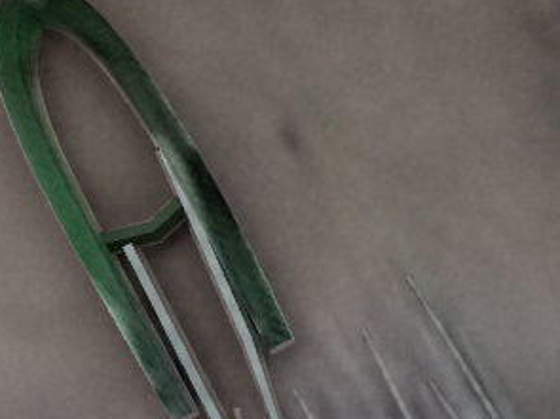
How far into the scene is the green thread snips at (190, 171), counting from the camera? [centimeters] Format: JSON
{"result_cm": 13.3}

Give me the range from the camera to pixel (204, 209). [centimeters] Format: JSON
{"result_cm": 13.2}

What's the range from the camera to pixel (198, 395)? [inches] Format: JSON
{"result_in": 5.0}

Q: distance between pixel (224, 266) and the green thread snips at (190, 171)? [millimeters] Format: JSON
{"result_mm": 15}

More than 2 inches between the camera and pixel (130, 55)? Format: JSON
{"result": true}

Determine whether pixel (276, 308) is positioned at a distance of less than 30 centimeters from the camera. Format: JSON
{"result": true}

